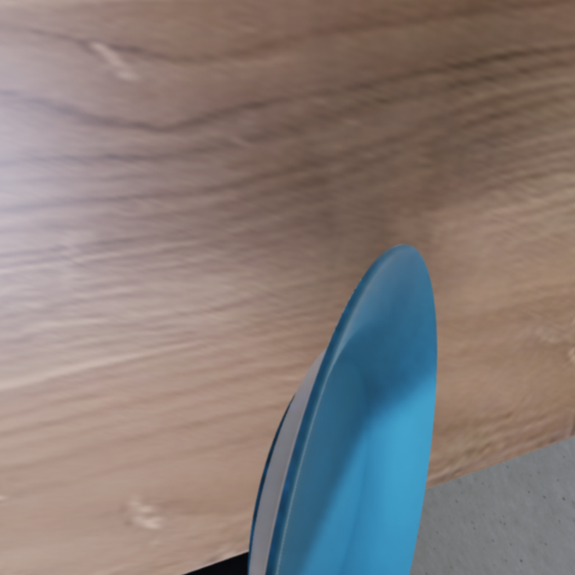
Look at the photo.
| camera depth of the blue round disc at (355, 511) | 0.132 metres. |
| the spot at (562, 157) depth estimate | 0.244 metres. |
| camera range gap the spot at (457, 432) over the spot at (200, 242) | 0.080 metres. |
